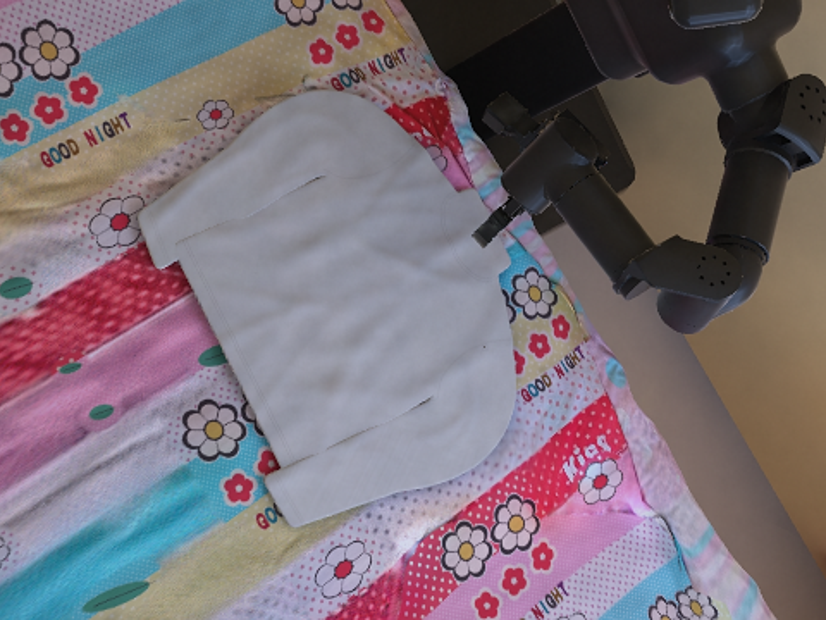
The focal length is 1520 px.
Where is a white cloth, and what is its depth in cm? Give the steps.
Position in the image: (322, 379)
Edge pixels: (259, 115), (443, 482)
Size in pixels = √((443 - 259)² + (482 - 115)²) = 411 px
True size ≈ 61.8 cm
Depth = focal length · true size / size in pixels = 1520 · 61.8 / 411 = 228.6 cm
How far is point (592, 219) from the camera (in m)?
1.972
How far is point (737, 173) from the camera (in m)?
2.032
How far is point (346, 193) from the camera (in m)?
2.321
